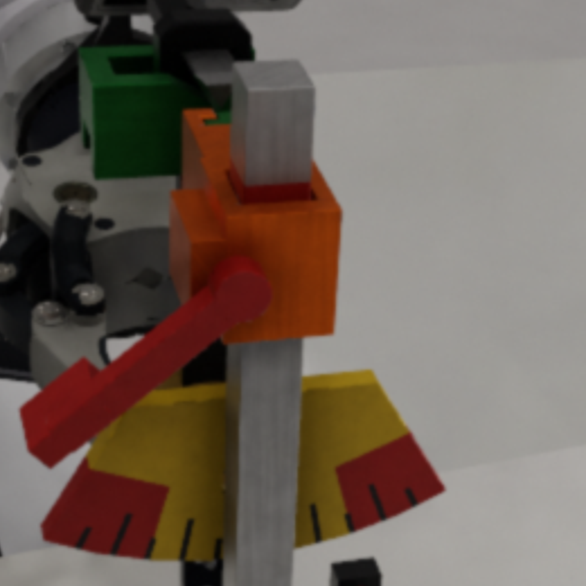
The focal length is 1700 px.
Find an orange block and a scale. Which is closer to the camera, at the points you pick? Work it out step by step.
Orange block: pixel (276, 291), depth ~ 35.2 cm
Scale: pixel (167, 476), depth ~ 39.4 cm
Compare the depths: 35.2 < 39.4
Closer to the camera: orange block
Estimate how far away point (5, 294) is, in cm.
49.1
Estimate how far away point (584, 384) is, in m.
2.117
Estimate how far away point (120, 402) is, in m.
0.346
